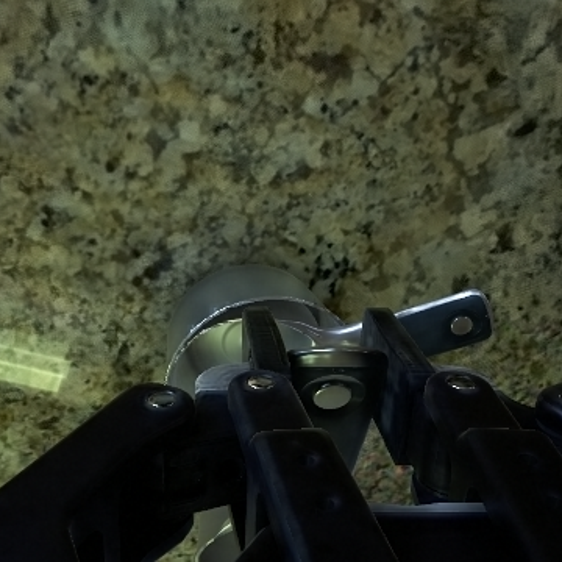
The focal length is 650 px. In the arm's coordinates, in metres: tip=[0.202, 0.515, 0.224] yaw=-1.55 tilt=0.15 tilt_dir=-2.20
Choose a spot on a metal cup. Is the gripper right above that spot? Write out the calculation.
Metal cup: at (269, 284)
Going straight down, the gripper lands at: (226, 187)
Offset right in the picture ≈ 0.014 m
Offset up in the picture ≈ -0.033 m
Picture right, in the arm's axes = (cos(yaw), sin(yaw)) = (cos(-1.55), sin(-1.55)) = (0.021, -1.000)
Picture up, in the arm's axes = (-sin(yaw), cos(yaw)) = (1.000, 0.021)
Move = offset right × picture right + offset up × picture up = 0.014 × (0.021, -1.000) + (-0.033) × (1.000, 0.021) = (-0.033, -0.015) m
Goal = tip + move = (0.202, 0.515) + (-0.033, -0.015) = (0.169, 0.500) m
Length of the move = √((-0.033)² + (-0.015)²) = 0.036 m
Lined up (within 0.02 m)? 0.036 ≥ 0.02, so no
